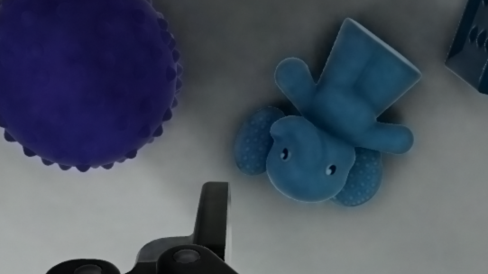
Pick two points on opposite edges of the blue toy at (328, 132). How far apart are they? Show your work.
Physical span ≈ 8.4 cm
Opposite edges: (291, 198), (382, 41)
Span in the image = sqrt((382 - 291)^2 + (198 - 41)^2) = 181 px
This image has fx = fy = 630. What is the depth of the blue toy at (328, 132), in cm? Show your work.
Distance from the camera = focal length * physical span / span in the image = 630 * 8.4 / 181 = 29.2 cm
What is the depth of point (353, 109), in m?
0.29
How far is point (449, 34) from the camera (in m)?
0.30
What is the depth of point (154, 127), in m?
0.26
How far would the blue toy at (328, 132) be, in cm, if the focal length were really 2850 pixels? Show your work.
Distance from the camera = focal length * physical span / span in the image = 2850 * 8.4 / 181 = 132.3 cm
